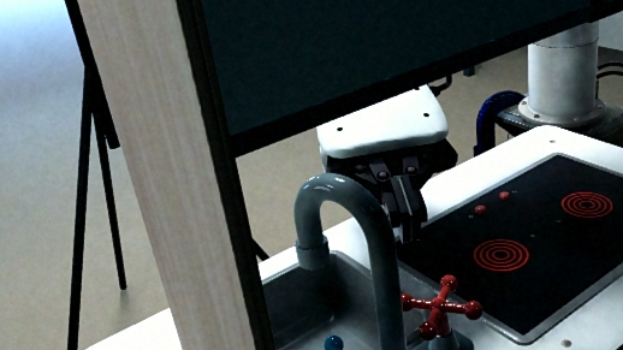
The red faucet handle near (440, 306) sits 46 cm from the camera.
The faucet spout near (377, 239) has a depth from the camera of 40 cm.
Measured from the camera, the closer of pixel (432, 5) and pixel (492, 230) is pixel (432, 5).
